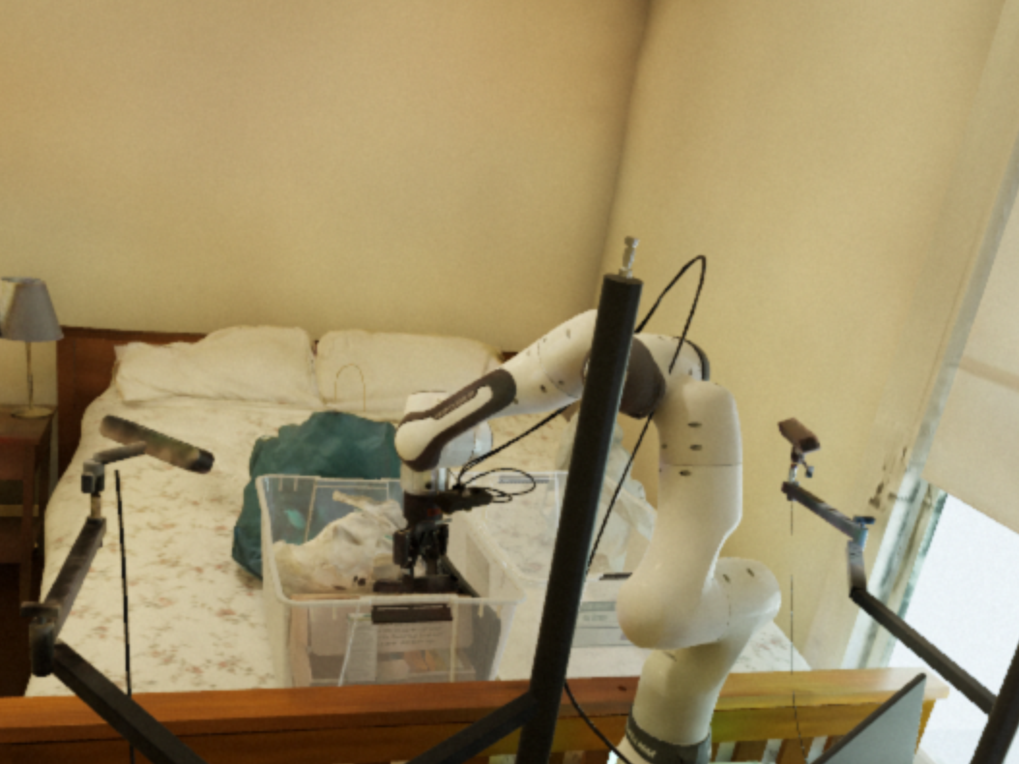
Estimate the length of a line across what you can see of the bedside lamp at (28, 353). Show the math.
Physical span ≈ 48.2 cm
Opposite edges: (28, 277), (28, 419)
Span in pixels = 419 - 277 = 142 px
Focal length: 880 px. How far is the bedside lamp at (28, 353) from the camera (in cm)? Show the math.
Depth = focal length · physical span / span in pixels = 880 · 48.2 / 142 = 298.7 cm
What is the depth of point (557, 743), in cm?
139.2
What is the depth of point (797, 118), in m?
2.24
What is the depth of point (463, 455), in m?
1.48
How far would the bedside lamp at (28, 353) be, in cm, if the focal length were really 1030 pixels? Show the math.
Depth = focal length · physical span / span in pixels = 1030 · 48.2 / 142 = 349.6 cm
